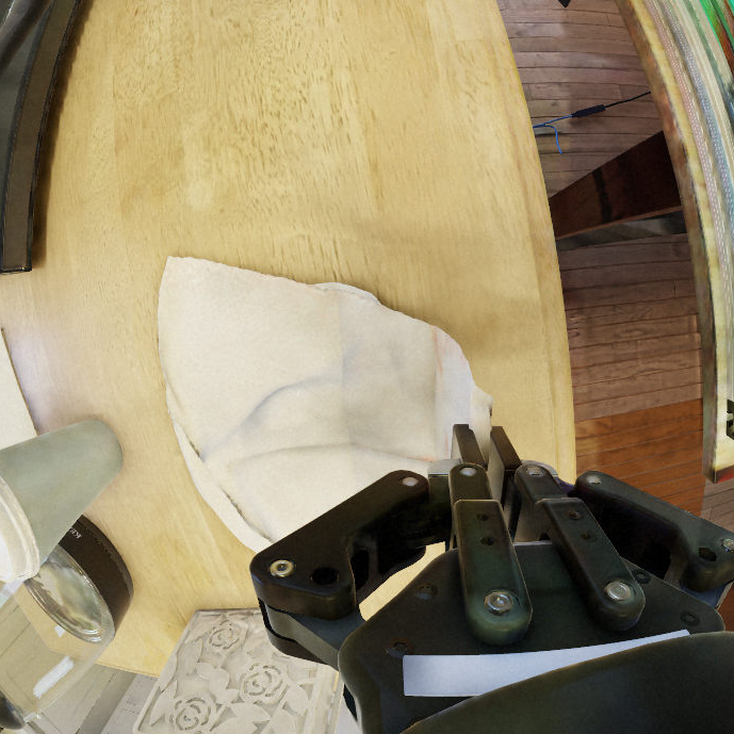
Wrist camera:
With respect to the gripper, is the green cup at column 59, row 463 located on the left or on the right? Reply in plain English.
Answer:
The green cup at column 59, row 463 is positioned to the gripper's left.
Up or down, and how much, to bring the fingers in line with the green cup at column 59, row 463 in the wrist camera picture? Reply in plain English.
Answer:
According to the wrist camera, the green cup at column 59, row 463 sits relative to the claw's center line at 1.5 inches down.
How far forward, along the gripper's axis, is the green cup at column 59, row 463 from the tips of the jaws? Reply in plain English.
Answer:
In the gripper's forward direction, the gap from the tips to the green cup at column 59, row 463 measures 1.7 inches.
